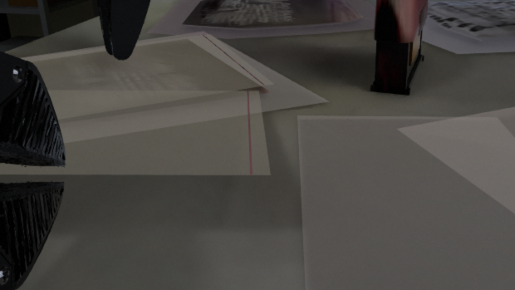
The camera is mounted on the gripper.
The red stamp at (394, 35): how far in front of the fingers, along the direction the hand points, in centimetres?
12.6 cm
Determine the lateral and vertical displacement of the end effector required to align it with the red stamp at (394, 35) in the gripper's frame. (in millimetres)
Right: 147 mm and up: 83 mm
